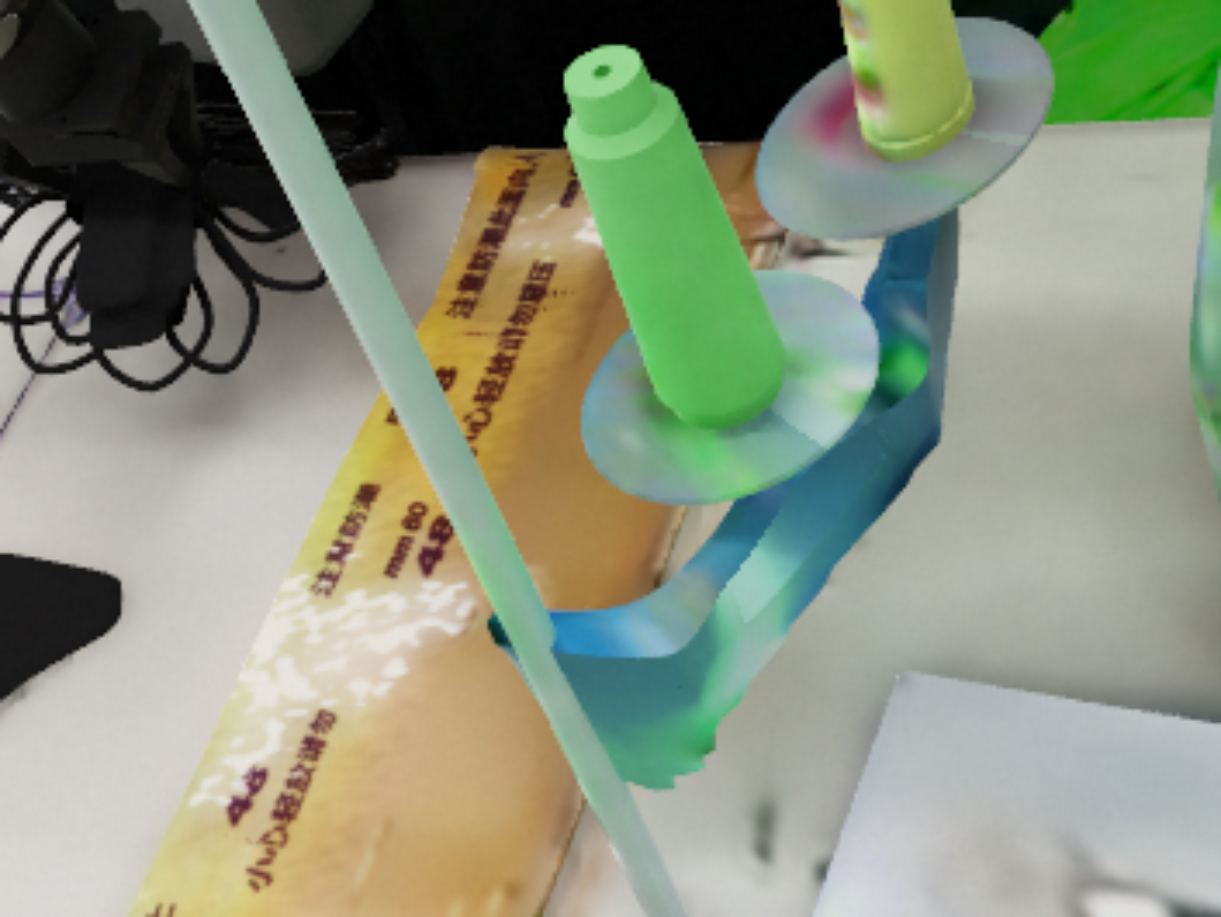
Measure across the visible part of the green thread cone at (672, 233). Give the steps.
Physical span ≈ 4.0 cm
Opposite edges: (609, 261), (726, 211)
Span in the image = √((726 - 609)² + (261 - 211)²) = 127 px
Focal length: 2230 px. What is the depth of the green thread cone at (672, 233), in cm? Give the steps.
Depth = focal length × physical span / span in the image = 2230 × 4.0 / 127 = 70.2 cm
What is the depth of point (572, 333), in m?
1.10
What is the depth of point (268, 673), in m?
1.02
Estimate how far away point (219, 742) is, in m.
1.00
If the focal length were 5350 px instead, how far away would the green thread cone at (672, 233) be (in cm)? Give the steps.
Depth = focal length × physical span / span in the image = 5350 × 4.0 / 127 = 168.5 cm
